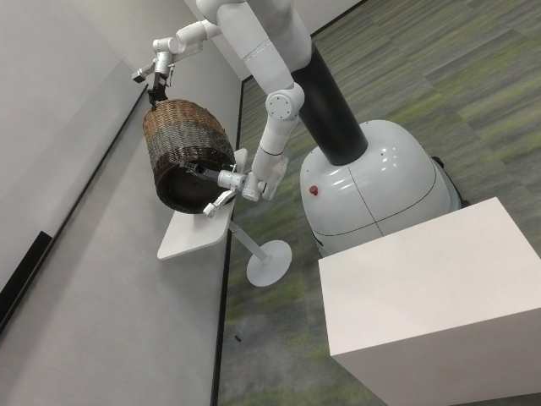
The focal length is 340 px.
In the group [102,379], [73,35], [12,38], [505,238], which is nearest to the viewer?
[505,238]

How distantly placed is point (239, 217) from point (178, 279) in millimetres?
790

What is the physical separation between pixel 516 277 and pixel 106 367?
1.232m

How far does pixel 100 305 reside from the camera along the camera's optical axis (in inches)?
48.22

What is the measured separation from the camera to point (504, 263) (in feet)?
2.562

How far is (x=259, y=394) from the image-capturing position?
56.59 inches

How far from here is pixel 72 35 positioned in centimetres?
171.1

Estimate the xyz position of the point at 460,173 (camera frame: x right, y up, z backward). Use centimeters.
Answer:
(86.5, 13.3, -161.1)

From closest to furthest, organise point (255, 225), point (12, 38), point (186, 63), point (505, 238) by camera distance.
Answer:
point (505, 238) → point (12, 38) → point (255, 225) → point (186, 63)

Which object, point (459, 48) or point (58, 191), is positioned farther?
point (459, 48)

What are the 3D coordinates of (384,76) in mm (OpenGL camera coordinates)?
(812, 908, -2495)

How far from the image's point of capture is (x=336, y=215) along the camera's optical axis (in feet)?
4.407

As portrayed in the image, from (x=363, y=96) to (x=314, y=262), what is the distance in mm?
1363

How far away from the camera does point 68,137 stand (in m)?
1.409

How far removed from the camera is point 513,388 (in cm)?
98.0

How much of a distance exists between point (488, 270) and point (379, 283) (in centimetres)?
24.0

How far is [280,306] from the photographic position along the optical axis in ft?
5.501

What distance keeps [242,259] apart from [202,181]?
33.20 inches

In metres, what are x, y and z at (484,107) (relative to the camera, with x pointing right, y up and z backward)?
(1.080, 0.481, -1.787)

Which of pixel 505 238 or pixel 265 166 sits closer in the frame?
pixel 505 238

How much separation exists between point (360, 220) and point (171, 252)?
2.612ft

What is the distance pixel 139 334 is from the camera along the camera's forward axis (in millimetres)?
1324

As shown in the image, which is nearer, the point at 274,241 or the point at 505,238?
the point at 505,238
